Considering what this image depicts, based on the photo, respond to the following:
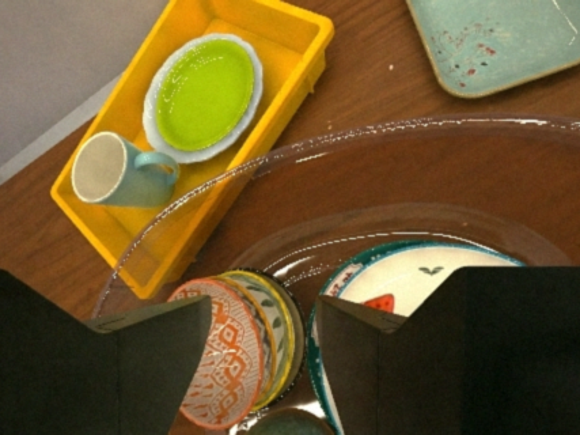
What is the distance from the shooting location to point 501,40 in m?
0.308

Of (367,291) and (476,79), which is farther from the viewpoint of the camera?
(476,79)

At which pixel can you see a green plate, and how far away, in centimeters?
(204, 118), 38.8 centimeters

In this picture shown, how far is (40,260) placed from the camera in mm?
489

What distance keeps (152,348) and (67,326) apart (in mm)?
25

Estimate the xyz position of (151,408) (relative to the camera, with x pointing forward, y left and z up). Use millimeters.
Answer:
(61, 29, -40)

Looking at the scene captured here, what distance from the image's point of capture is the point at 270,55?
40.3 cm

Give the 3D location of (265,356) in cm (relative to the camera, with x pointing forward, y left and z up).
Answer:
(21.8, 1.8, -10.3)

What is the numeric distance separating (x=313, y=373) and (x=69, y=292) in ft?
1.339

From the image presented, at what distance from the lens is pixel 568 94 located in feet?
0.945

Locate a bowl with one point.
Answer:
[262, 301]

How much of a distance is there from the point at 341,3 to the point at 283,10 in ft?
0.324

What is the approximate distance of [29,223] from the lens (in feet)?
1.691

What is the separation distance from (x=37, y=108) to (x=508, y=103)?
0.705 metres

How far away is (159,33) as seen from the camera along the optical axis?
0.404 meters

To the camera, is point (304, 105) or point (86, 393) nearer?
point (86, 393)

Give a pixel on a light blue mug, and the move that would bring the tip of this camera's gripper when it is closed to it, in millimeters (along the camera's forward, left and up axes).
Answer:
[101,173], offset (269, 234, 90)

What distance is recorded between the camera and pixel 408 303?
26.1 cm

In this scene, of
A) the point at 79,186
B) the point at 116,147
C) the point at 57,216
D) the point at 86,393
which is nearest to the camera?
the point at 86,393

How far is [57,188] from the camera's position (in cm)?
41.1

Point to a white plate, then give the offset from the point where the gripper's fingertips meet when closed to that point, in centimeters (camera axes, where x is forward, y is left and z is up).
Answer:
(147, 123), offset (30.2, 18.9, 16.4)
